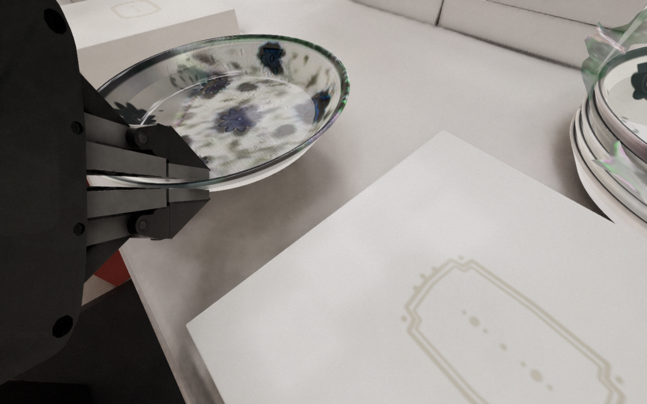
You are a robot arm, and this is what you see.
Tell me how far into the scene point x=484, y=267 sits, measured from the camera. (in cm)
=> 13.1 cm
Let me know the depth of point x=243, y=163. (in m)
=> 0.179 m
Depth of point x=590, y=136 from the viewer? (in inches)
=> 6.9 in
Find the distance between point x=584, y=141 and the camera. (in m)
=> 0.183 m
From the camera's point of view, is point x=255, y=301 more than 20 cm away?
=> No
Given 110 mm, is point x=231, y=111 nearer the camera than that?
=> No
